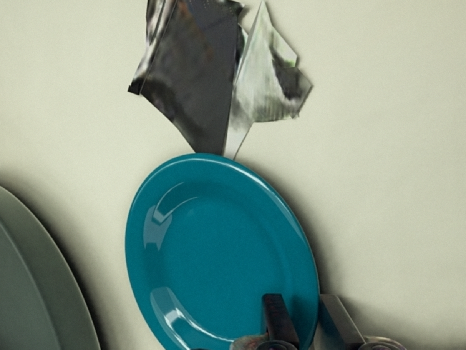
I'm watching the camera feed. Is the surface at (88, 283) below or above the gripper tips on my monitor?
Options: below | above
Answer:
above
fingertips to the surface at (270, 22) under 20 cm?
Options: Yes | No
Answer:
Yes
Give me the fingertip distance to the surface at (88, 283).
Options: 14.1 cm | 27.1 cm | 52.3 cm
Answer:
14.1 cm
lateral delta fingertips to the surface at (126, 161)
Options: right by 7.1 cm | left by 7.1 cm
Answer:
left by 7.1 cm
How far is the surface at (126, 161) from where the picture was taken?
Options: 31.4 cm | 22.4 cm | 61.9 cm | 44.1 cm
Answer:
22.4 cm
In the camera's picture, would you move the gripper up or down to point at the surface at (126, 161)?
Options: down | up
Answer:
up
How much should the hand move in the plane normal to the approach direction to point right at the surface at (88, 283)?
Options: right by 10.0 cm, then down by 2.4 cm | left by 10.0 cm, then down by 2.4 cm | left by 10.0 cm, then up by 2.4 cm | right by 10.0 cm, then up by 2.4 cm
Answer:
left by 10.0 cm, then down by 2.4 cm
